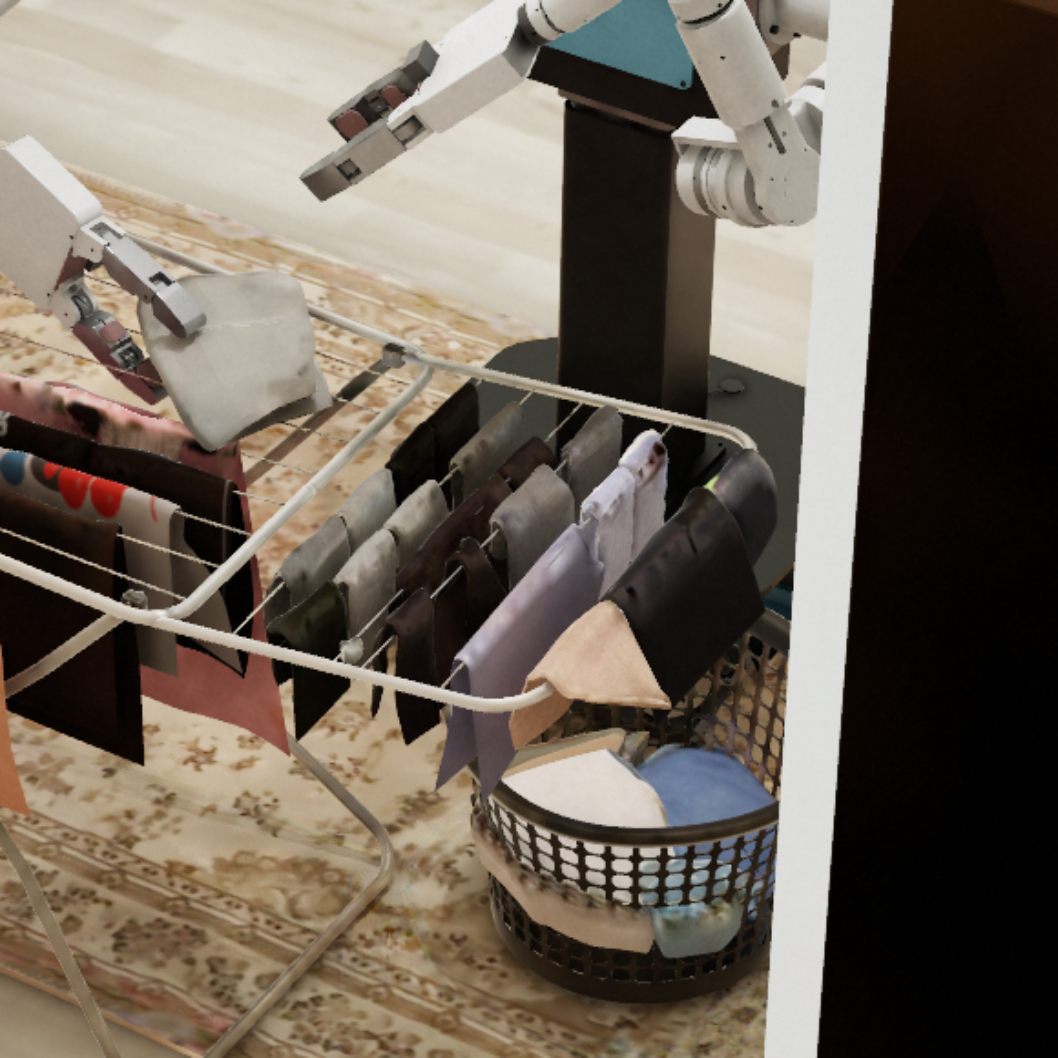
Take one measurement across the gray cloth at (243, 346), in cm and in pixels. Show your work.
Physical size ≈ 17.6 cm
Opposite edges: (160, 378), (311, 321)
Size in the image = √((311 − 160)² + (378 − 321)²) = 161 px
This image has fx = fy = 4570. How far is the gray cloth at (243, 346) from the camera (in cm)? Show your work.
Depth = focal length × physical size ÷ size in the image = 4570 × 17.6 ÷ 161 = 499.6 cm
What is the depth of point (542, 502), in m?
4.636
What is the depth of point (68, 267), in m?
4.901
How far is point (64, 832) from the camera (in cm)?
539.8
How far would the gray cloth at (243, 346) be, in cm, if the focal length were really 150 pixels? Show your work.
Depth = focal length × physical size ÷ size in the image = 150 × 17.6 ÷ 161 = 16.4 cm
